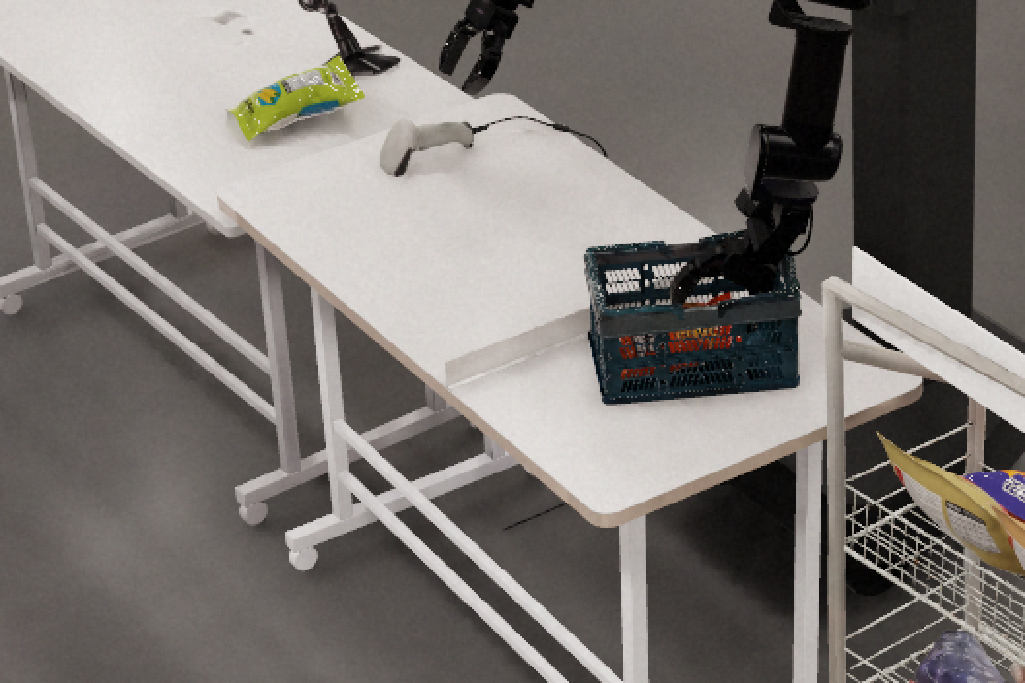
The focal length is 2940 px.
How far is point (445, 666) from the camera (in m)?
5.134
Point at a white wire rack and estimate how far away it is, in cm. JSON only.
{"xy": [930, 354], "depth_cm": 349.5}
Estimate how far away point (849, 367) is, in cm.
447.8
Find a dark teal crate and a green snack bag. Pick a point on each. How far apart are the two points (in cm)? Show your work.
Dark teal crate: at (752, 369), depth: about 441.6 cm
Green snack bag: at (303, 103), depth: about 526.0 cm
Gap across the image: about 88.4 cm
Depth gap = 526.0 - 441.6 = 84.4 cm
Total distance = sqrt(gap across the image^2 + depth gap^2) = sqrt(88.4^2 + 84.4^2) = 122.2 cm
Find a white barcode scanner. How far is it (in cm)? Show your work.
Location: (393, 156)
Edges: (380, 155), (465, 121)
Apparent size = sqrt((465 - 380)^2 + (155 - 121)^2) = 92 px
Physical size: about 16.3 cm
Distance from the camera = focal length * physical size / apparent size = 2940 * 16.3 / 92 = 520.9 cm
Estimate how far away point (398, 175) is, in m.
5.049
